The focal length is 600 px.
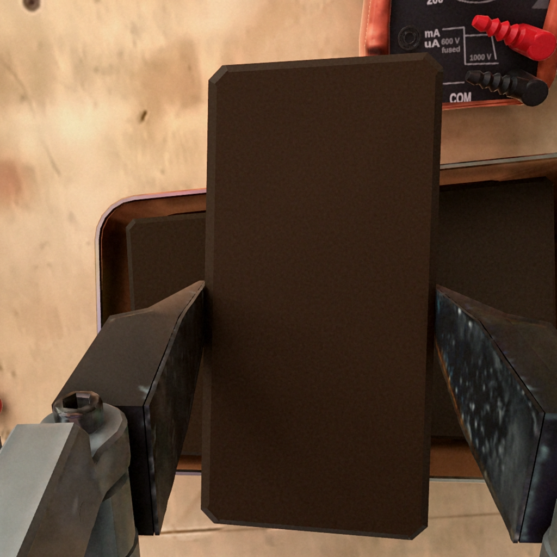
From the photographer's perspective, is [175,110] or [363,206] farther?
[175,110]

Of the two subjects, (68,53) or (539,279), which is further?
(68,53)

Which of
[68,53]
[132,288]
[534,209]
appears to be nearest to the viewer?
[132,288]

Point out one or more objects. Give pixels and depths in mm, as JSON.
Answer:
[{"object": "black banana plug", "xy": [525, 84], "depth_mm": 235}, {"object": "red banana plug", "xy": [517, 37], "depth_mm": 225}]

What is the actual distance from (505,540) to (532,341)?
0.879ft

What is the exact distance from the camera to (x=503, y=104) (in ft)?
0.85

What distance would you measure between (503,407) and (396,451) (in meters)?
0.04

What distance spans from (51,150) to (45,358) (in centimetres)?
10.6

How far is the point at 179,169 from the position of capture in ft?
0.98

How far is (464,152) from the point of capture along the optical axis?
0.30m

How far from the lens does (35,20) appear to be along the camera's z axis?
29.5 centimetres

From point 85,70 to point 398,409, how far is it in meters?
0.25

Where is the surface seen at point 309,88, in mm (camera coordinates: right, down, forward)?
(6, -37, 117)

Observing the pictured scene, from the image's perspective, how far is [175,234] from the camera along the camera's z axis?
0.22 metres

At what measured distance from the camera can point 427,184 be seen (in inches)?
4.65

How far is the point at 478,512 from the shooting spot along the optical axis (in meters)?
0.31

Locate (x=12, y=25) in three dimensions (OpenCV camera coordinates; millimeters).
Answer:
(-132, -125, 296)

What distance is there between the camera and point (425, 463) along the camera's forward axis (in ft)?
0.40
